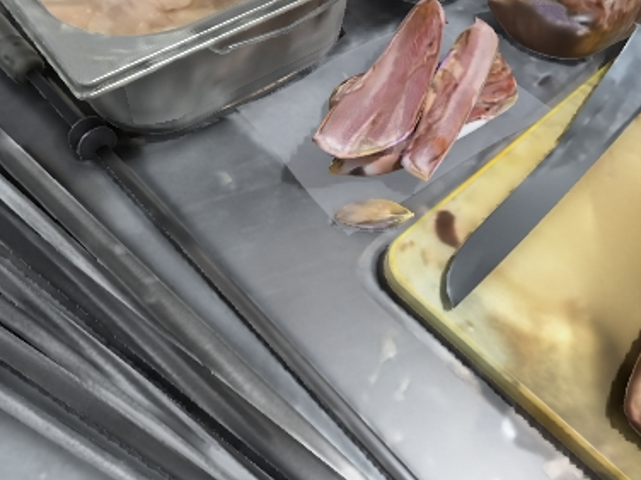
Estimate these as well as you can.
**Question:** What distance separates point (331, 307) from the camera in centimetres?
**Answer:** 34.1 cm

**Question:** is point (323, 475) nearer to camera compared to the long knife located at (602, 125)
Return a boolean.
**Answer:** true

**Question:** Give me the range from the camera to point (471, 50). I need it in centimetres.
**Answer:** 42.3 cm

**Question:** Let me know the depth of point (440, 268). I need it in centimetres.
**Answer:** 34.6 cm

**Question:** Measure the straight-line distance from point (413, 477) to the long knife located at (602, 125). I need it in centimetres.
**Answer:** 27.5 cm

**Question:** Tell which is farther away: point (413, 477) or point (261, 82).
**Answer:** point (261, 82)

